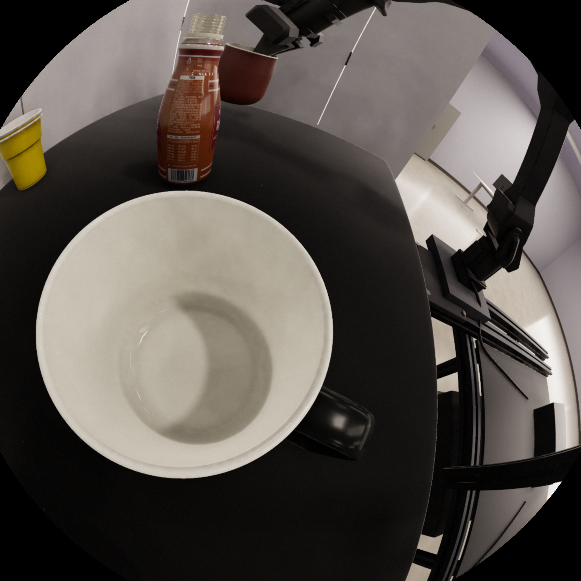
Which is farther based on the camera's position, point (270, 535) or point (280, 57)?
point (280, 57)

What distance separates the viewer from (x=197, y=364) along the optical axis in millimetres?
118

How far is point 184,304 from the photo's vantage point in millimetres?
131

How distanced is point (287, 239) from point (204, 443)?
4.03 inches

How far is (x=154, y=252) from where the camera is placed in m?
0.086

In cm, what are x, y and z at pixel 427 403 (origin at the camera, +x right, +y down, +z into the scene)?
(11.9, 9.8, 15.7)

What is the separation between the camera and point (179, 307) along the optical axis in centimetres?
13.0

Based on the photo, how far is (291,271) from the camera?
0.260 ft

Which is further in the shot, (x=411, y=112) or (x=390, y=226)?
(x=411, y=112)

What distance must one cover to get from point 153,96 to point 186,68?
0.472 metres

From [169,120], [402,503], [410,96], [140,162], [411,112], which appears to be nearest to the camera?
[402,503]

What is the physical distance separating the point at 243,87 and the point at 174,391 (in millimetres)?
345

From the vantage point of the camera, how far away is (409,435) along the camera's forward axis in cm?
13.7

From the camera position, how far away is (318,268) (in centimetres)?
19.3

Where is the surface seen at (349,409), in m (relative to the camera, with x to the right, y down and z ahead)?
(0.017, 0.035, 0.059)

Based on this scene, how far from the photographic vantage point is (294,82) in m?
0.373

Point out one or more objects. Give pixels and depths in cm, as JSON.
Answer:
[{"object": "black mug", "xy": [158, 336], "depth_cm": 11.8}, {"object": "brown coffee bottle", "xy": [188, 165], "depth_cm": 17.1}]
